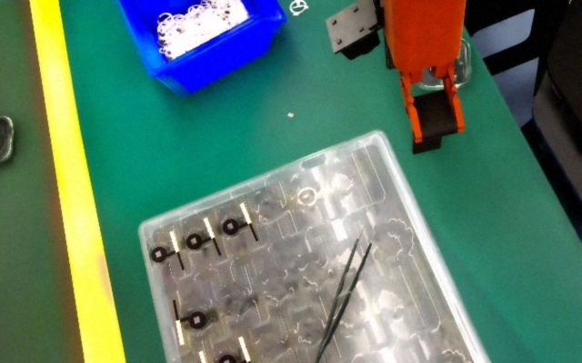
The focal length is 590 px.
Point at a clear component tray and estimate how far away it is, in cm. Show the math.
Pixel: (277, 270)
Opposite edges: (164, 352), (437, 244)
Span in the image = sqrt((437 - 164)^2 + (352 - 244)^2) = 294 px
Physical span: about 22.6 cm
Depth = focal length * physical span / span in the image = 590 * 22.6 / 294 = 45.4 cm
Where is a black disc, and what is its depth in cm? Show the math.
Pixel: (230, 228)
Opposite edges: (224, 232), (250, 221)
Span in the image = sqrt((250 - 224)^2 + (232 - 221)^2) = 28 px
Physical span: about 2.4 cm
Depth = focal length * physical span / span in the image = 590 * 2.4 / 28 = 50.6 cm
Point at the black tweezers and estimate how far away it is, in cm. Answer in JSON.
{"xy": [328, 338], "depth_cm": 43.4}
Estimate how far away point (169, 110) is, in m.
0.56
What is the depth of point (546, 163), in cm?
123.0
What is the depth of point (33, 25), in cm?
64.6
